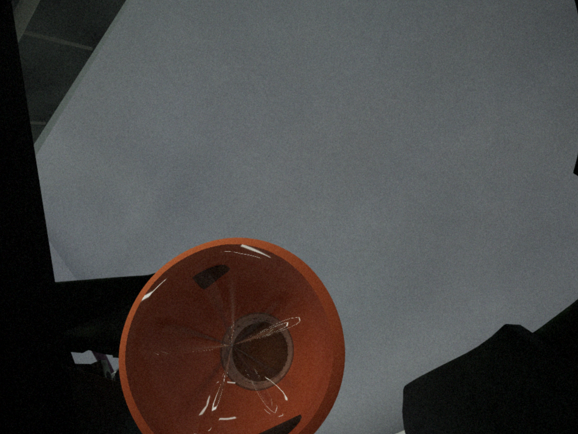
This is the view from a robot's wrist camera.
Q: Relative to the camera, is pixel <128, 306> nearer than the orange bottle seen at <224, 342>? Reply YES or NO.
A: NO
Q: Is it the case that pixel <467, 137> lies farther from the camera than pixel <258, 140>? Reply YES or NO.
A: NO
Q: Compare the depth of pixel <328, 31> and pixel <268, 162>. Which is farther?
A: pixel <268, 162>
Q: I need to know if pixel <289, 41> is closer than 32 centimeters to the camera. Reply YES or NO.
A: NO
Q: What's the depth to pixel <465, 368>? In centimetres, please. Leave out the unit.
A: 7.3
Q: Pixel <258, 140> is how far from the orange bottle seen at <224, 342>? In centimetres, please. Leave out the unit.
A: 49.2
